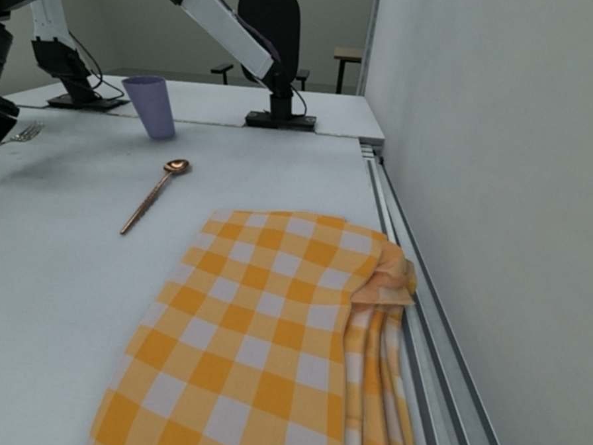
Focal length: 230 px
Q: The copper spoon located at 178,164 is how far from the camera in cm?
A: 48.9 cm
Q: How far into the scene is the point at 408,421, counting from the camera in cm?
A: 19.3 cm
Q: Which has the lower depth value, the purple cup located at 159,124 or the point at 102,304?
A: the point at 102,304
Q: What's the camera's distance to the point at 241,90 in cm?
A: 93.9 cm
